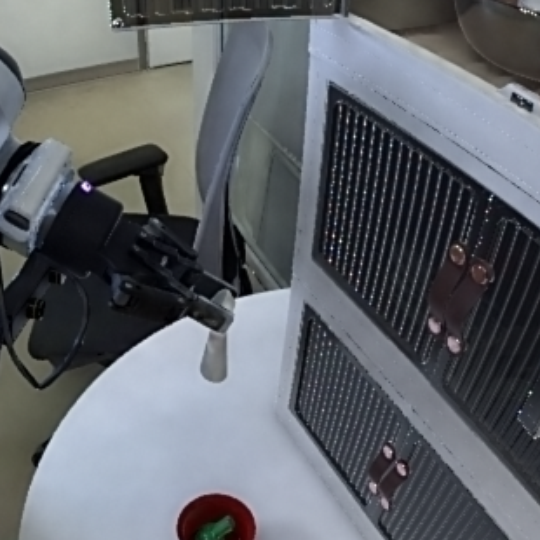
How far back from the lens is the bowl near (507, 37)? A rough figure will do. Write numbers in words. Nineteen inches
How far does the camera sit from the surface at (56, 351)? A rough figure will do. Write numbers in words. Fifty-one inches
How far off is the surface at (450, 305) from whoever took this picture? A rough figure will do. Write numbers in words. Nineteen inches
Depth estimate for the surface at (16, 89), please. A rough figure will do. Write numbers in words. Sixteen inches
